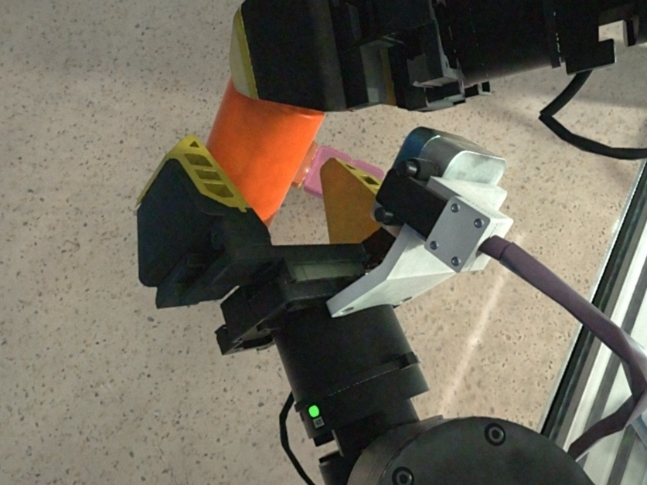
What distance separates the spot at pixel (190,425) from the camera?
Answer:
It's 13.3 inches away.
Which one is more distant from the lens: the spot at pixel (569,228) or the spot at pixel (66,345)?
Answer:
The spot at pixel (569,228), I'd say.
How far would I have to move to get from the spot at pixel (569,228) to the spot at pixel (543,28) in a straight line?
Answer:
That's roughly 11.3 inches.
depth from camera for the spot at pixel (543,28)
Answer:
Approximately 6.4 inches.
